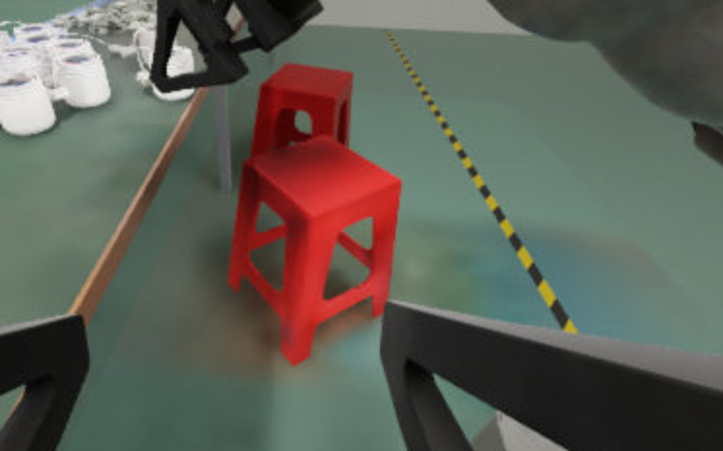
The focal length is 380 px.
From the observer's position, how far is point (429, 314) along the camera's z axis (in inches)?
2.71

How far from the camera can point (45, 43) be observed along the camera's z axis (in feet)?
1.354

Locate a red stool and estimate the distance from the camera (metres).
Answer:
[303,198], 0.834 metres

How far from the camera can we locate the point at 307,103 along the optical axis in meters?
1.338

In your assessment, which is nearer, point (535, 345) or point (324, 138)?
point (535, 345)

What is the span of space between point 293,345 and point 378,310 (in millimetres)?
322

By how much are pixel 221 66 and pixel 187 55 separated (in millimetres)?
282

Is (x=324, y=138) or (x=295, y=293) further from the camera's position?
(x=324, y=138)

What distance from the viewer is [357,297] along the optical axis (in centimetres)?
109.4

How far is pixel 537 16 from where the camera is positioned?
0.882ft

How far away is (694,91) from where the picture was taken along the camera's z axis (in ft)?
1.074

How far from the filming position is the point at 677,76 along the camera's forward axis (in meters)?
0.313

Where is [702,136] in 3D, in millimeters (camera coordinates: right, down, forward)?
(302, -83, 472)

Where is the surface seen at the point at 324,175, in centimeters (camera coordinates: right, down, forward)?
(-11.6, -11.8, 92.3)

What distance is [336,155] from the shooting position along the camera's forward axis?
1.005m

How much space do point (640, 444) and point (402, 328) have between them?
45 mm

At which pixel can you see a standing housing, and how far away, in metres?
[76, 74], 0.369 metres

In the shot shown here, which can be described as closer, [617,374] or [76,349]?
[617,374]

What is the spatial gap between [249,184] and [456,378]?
36.88 inches
